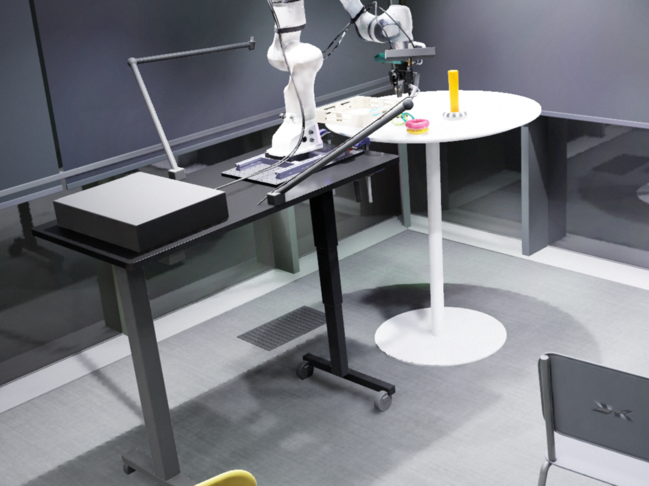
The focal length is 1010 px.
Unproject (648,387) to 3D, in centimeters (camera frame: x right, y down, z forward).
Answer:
(81.4, 36.3, 252.7)

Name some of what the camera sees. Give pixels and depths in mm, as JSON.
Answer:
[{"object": "orange post", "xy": [452, 73], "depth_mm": 4088}, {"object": "wooden tray", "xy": [358, 115], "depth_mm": 4107}]

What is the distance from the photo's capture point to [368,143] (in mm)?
3849

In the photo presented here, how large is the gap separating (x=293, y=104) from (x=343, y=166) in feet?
0.976

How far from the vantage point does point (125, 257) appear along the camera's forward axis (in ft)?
9.922

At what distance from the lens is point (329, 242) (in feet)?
12.911

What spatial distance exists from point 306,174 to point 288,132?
41.3cm

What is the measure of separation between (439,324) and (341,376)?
65.7 centimetres

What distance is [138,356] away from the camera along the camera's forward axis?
341.2 cm

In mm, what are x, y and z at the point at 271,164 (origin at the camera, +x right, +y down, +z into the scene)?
(-197, -291, 3743)

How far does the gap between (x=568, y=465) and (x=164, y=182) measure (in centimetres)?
159.2

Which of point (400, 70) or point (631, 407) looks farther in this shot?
point (400, 70)

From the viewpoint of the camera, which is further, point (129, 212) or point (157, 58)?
point (157, 58)

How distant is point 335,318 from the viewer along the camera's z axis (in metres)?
4.055

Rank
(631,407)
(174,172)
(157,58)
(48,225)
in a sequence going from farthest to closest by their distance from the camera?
(157,58), (174,172), (48,225), (631,407)

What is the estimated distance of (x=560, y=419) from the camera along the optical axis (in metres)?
2.776

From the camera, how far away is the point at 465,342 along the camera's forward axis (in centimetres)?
453.9

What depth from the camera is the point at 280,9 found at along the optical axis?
357.7 cm
